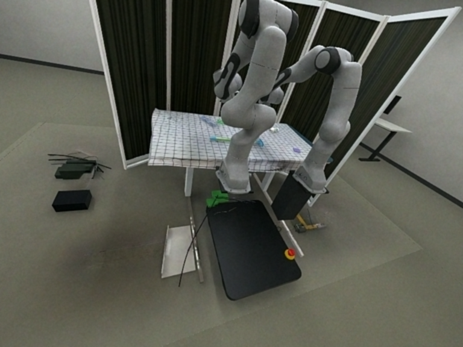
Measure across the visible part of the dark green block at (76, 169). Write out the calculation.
Actual size ~ 17.9 cm
Edge pixels: (76, 160), (76, 179)
Size in pixels = 179 - 160 = 19 px
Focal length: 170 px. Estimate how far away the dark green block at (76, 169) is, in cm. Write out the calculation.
Depth = focal length * actual size / size in pixels = 170 * 17.9 / 19 = 160.2 cm
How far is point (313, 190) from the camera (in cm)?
97.7
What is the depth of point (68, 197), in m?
1.277
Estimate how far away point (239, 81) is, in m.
0.945
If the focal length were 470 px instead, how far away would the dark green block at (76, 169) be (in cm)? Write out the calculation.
Depth = focal length * actual size / size in pixels = 470 * 17.9 / 19 = 442.8 cm
